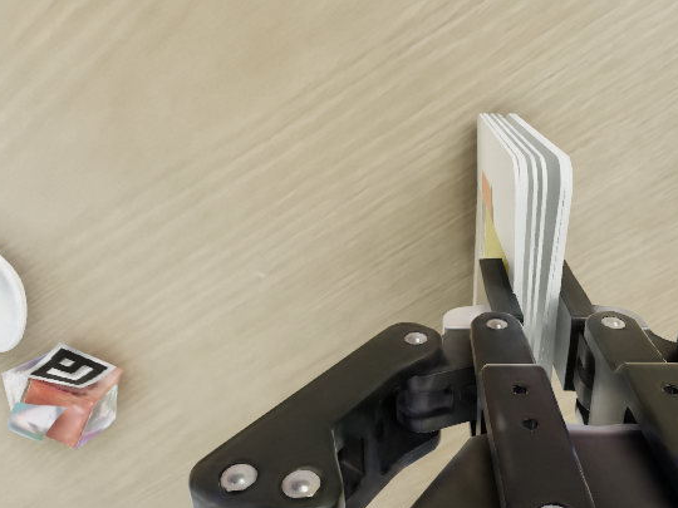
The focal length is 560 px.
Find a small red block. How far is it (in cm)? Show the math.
Position in the image: (62, 399)
Endpoints: (50, 437), (68, 346)
Size in pixels = √((68 - 50)² + (437 - 346)²) = 93 px
Actual size ≈ 4.1 cm
Depth = focal length · actual size / size in pixels = 560 · 4.1 / 93 = 24.7 cm
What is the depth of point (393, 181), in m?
0.238
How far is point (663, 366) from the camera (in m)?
0.100
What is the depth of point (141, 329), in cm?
26.6
